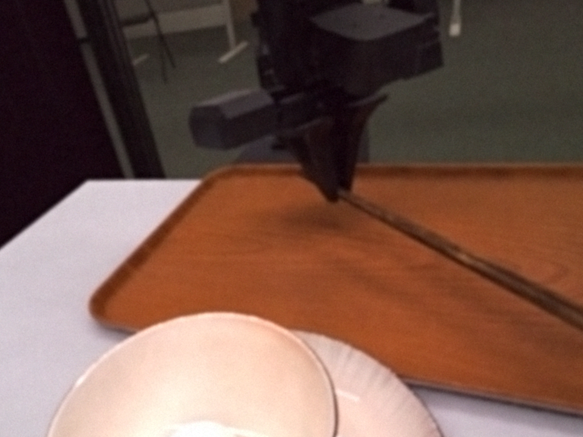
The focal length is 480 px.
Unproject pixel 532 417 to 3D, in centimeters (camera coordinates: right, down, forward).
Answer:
(11.8, 10.0, 24.6)

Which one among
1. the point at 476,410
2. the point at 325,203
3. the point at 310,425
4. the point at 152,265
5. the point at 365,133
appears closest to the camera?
the point at 310,425

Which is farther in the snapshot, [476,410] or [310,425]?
[476,410]

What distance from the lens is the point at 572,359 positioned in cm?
27.2

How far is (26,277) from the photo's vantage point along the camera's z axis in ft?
1.354

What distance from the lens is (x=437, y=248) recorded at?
307 millimetres

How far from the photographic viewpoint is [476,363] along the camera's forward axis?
275 millimetres

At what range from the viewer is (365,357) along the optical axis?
9.91 inches

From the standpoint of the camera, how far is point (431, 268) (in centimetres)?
35.4

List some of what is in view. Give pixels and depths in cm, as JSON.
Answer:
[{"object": "brown wooden chopstick", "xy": [538, 301], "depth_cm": 26.0}]

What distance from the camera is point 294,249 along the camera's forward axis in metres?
0.395

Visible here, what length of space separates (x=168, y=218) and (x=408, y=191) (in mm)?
225

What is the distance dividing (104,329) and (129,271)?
6.5 cm

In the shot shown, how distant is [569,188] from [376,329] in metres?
0.229

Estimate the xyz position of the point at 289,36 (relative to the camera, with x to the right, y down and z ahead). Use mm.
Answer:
(-4, -116, 321)

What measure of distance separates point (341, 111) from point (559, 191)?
0.199 m

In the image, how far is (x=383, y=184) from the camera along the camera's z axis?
0.476m

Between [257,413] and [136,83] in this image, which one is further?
[136,83]
